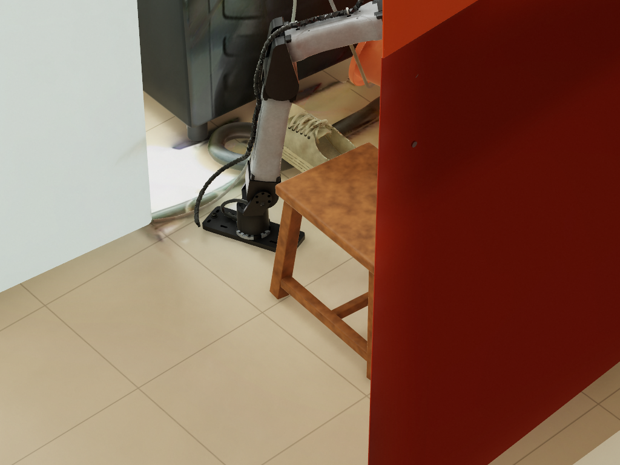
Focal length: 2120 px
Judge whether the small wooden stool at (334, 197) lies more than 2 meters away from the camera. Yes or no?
Yes.
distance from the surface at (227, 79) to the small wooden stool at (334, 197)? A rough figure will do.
0.6 meters.
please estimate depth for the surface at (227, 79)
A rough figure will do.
4.3 meters.
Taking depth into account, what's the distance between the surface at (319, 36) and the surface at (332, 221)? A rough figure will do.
0.3 meters.
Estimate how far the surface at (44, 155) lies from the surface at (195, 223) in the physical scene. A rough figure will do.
0.4 meters.
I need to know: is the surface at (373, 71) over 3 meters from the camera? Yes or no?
Yes.
